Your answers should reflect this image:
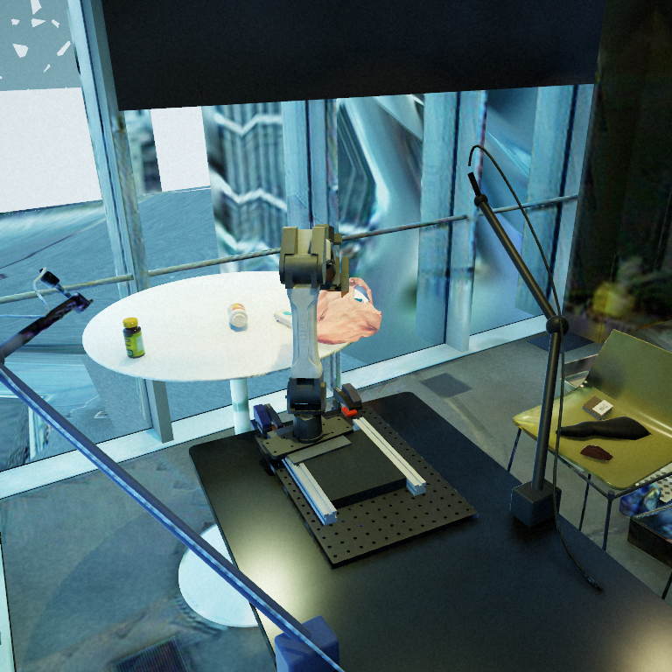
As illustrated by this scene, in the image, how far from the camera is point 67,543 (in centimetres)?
255.0

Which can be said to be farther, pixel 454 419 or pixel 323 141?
pixel 454 419

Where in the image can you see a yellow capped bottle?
(136, 337)

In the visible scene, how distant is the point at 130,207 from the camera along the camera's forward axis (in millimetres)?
2692

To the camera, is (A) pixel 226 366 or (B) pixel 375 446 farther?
(A) pixel 226 366

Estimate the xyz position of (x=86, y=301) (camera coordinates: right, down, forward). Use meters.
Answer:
(-0.507, -0.070, 1.252)

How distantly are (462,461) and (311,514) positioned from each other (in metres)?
0.371

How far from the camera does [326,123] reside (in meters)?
3.011

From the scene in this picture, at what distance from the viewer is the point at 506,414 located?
3.395m

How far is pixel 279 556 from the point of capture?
1103 mm

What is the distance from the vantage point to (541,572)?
1049mm

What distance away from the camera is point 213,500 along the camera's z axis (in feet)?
4.109

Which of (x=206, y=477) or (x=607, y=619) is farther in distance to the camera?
(x=206, y=477)

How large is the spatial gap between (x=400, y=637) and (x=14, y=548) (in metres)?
2.175

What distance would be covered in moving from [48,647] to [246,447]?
130.4 centimetres

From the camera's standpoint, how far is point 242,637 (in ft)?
6.957

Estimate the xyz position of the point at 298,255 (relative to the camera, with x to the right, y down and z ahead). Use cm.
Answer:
(-7.6, -16.5, 126.7)

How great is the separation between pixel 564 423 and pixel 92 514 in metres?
2.011
